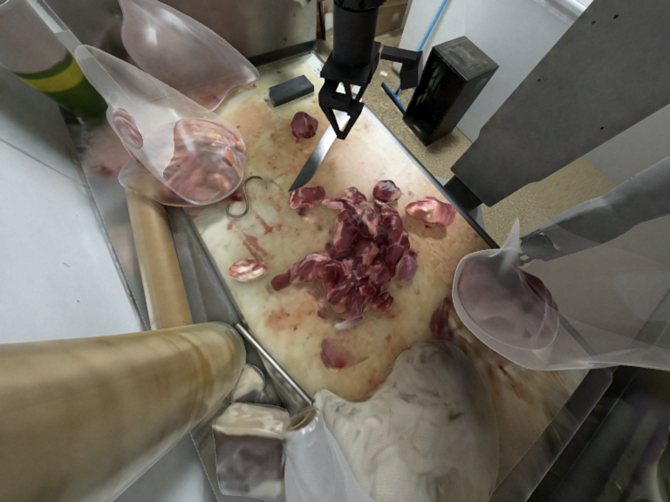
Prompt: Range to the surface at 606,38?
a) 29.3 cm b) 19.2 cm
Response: a)

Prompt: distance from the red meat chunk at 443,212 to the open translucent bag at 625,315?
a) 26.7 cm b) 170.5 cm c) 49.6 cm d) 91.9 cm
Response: a)

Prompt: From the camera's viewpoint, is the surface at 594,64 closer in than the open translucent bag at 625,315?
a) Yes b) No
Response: b)

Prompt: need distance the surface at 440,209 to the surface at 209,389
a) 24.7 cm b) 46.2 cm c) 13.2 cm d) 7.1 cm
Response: b)

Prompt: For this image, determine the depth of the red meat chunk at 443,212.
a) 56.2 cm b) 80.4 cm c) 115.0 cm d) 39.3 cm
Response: d)

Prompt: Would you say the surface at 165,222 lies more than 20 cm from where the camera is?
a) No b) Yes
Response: b)

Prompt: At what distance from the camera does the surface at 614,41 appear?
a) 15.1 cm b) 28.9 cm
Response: b)

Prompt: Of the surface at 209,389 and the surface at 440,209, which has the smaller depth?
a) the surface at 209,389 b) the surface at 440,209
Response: a)

